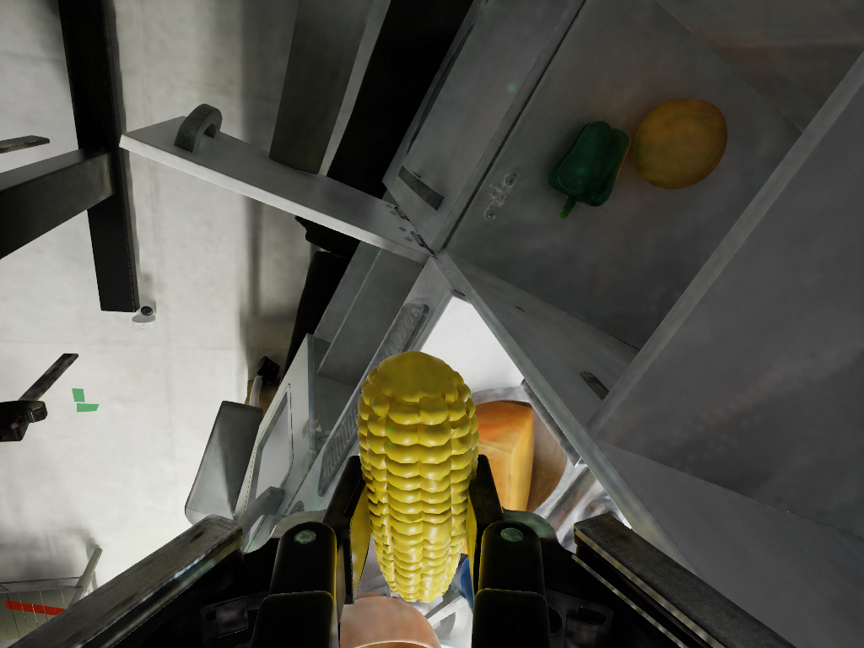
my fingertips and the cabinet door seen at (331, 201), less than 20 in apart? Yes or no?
yes
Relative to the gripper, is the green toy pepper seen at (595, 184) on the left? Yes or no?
no
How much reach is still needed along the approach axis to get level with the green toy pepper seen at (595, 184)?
roughly 25 cm
